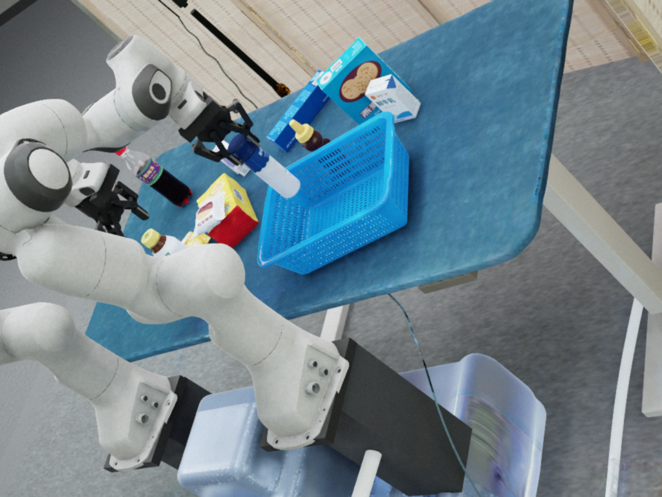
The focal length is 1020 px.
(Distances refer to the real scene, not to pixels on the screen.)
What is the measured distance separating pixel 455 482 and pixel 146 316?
29.38 inches

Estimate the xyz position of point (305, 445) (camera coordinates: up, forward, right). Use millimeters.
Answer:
(-352, 1830, -46)

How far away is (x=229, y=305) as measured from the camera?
5.582 feet

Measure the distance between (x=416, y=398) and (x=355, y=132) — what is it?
1.826ft

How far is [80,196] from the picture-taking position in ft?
6.92

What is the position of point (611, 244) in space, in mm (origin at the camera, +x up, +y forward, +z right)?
(9, 2224, 608)

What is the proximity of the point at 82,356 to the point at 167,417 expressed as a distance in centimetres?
23.0

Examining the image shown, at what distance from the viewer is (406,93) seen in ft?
7.14

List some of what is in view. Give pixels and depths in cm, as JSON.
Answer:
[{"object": "blue basket", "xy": [392, 206], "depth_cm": 196.0}, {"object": "bread snack", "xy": [209, 219], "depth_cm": 234.5}, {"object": "white carton", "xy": [384, 99], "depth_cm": 216.8}]

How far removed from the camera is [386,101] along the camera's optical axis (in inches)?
85.44

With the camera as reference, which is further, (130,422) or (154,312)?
(130,422)

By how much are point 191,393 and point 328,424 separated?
0.54m

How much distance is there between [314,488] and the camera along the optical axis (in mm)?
2042

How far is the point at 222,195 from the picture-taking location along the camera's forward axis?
2429 mm

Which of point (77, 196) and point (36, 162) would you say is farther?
point (77, 196)

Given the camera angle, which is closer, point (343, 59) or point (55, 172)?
point (55, 172)

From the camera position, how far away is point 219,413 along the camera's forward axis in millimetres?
2081

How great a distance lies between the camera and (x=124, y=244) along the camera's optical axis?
63.69 inches
